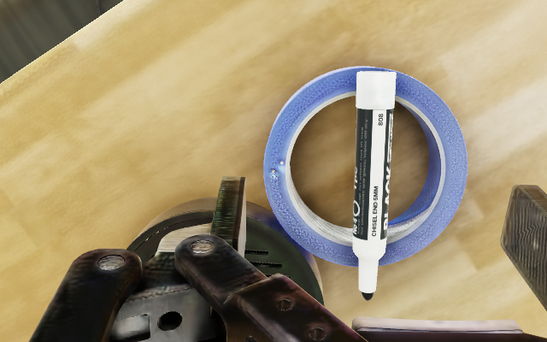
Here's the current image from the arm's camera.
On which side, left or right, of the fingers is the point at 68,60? For the point at 68,60, it's left.
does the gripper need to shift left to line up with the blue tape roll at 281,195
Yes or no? Yes
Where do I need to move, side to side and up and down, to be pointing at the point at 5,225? About 189 millimeters to the left and 79 millimeters down.
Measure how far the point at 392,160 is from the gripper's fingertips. About 127 millimeters straight-line.
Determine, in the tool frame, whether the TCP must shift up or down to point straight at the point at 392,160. To aim directly at the point at 392,160, the end effector must shift, in its own frame, down.
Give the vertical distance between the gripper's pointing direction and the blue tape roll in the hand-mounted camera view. Go 47 millimeters down.
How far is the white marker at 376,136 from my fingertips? The white marker is 82 millimeters away.
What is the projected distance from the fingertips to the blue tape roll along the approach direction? Looks like 91 millimeters.
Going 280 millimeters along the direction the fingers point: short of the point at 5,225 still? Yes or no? No
